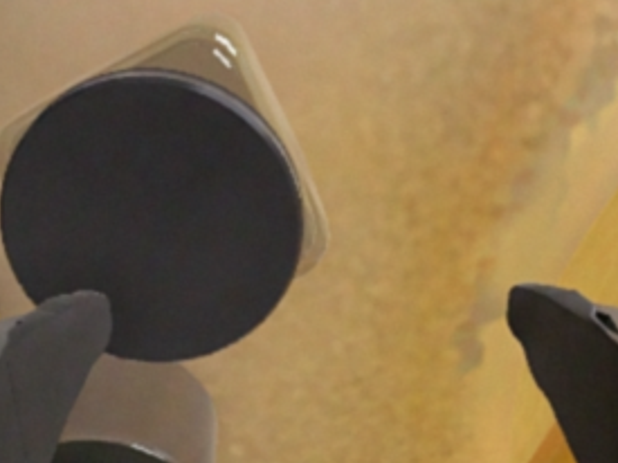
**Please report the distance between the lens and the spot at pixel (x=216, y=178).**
Approximately 5.6in.

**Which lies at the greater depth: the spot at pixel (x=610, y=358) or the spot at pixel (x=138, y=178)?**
Farther: the spot at pixel (x=138, y=178)

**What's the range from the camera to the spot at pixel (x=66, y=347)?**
Around 4.0in.

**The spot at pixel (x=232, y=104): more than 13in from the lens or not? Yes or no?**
no

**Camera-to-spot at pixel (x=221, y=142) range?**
The camera is 5.4in from the spot at pixel (x=221, y=142).

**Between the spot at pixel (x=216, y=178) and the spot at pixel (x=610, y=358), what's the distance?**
Roughly 3.5in.

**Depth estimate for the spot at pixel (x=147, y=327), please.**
Roughly 6.0in from the viewpoint.

